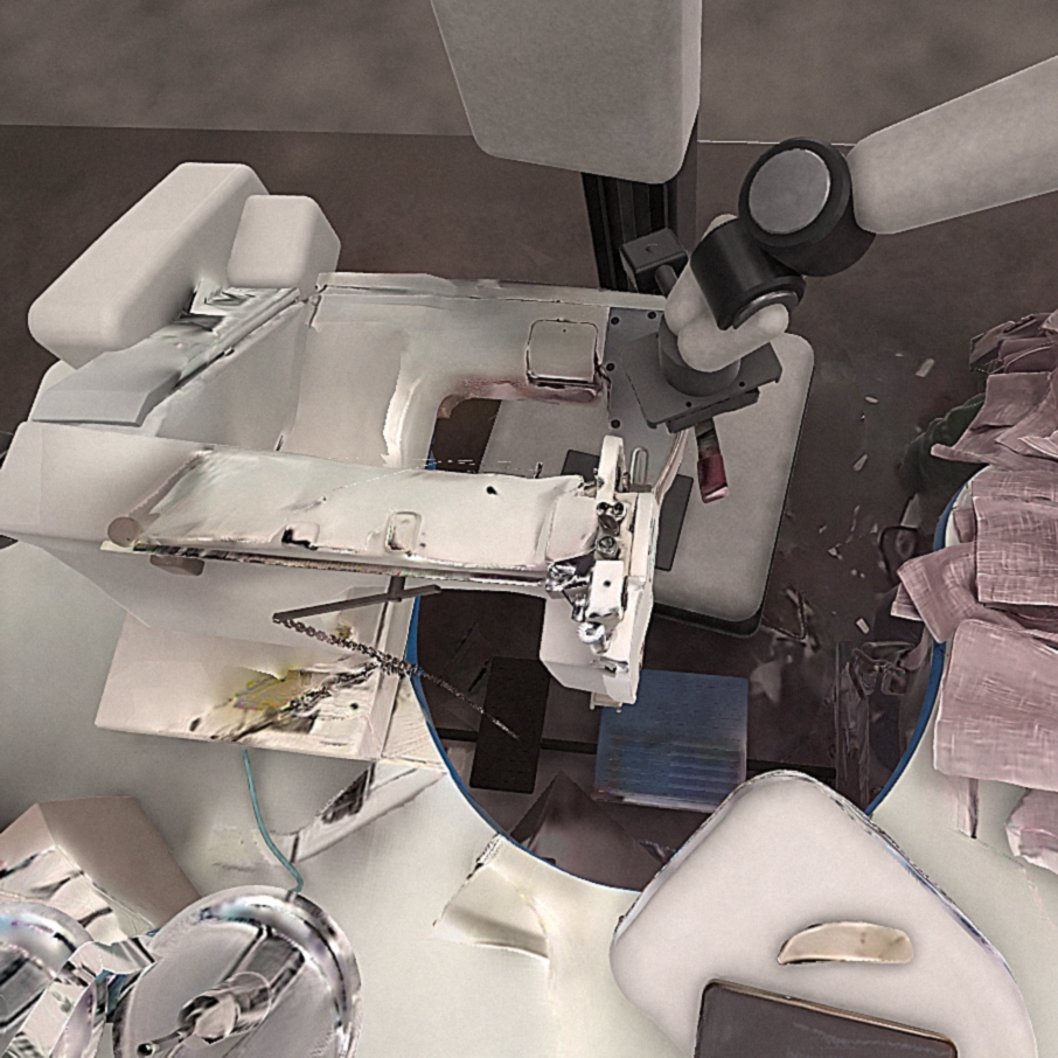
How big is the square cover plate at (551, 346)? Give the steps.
Actual size ≈ 6.4 cm
Edges: (529, 347), (596, 352)
Size in the image = √((596 − 529)² + (352 − 347)²) = 67 px
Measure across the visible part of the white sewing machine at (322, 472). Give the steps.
Actual size ≈ 43.6 cm
Edges: (32, 421), (658, 533)
Size in the image = √((658 − 32)² + (533 − 421)²) = 636 px
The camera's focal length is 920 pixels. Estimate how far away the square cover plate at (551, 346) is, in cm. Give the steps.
Depth = focal length × actual size / size in the image = 920 × 6.4 / 67 = 87.9 cm
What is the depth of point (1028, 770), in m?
0.646
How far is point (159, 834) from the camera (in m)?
0.769
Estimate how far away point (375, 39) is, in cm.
202.3
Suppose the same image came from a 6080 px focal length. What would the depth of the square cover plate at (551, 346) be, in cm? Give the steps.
Depth = focal length × actual size / size in the image = 6080 × 6.4 / 67 = 580.8 cm
